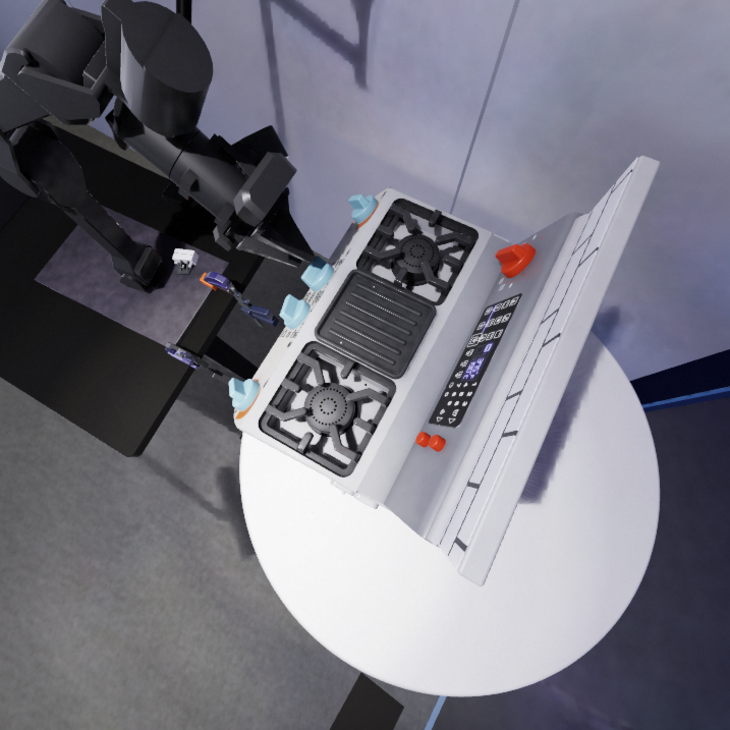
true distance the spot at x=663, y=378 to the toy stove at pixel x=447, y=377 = 1399 millimeters
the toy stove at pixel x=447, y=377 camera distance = 380 millimeters
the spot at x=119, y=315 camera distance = 740 millimeters
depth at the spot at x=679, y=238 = 838 millimeters
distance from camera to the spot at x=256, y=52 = 1120 millimeters
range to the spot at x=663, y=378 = 1269 millimeters
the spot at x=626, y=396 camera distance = 721 millimeters
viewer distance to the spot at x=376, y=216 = 446 millimeters
